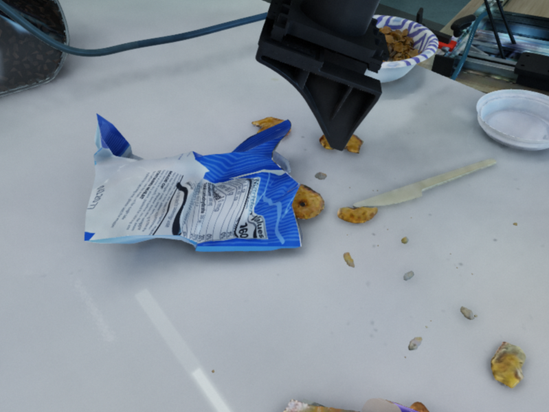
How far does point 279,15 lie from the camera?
31.0 cm

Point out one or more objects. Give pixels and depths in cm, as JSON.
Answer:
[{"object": "blue cable", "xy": [200, 31], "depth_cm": 54.3}, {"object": "open blue snack bag", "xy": [207, 191], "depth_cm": 33.5}]

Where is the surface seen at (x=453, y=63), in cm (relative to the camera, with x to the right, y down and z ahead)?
(31.8, -25.3, 74.6)

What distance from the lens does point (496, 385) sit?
255 mm

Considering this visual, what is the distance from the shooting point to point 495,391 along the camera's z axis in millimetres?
253

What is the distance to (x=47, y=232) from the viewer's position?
0.37m

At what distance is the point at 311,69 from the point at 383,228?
0.14 m

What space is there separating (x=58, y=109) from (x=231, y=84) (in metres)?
0.20

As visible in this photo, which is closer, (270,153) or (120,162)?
(120,162)

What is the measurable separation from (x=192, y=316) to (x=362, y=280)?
0.12 metres

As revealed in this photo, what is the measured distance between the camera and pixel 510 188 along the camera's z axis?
14.66 inches

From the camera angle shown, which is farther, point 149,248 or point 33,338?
point 149,248

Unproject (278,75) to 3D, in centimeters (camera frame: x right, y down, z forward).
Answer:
(0.6, -16.6, 54.4)

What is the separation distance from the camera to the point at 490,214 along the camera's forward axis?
35.2 cm

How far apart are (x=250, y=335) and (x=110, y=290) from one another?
0.366 ft

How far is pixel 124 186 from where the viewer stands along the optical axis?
1.070 feet

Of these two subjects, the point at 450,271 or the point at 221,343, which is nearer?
the point at 221,343

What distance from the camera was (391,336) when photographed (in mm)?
282
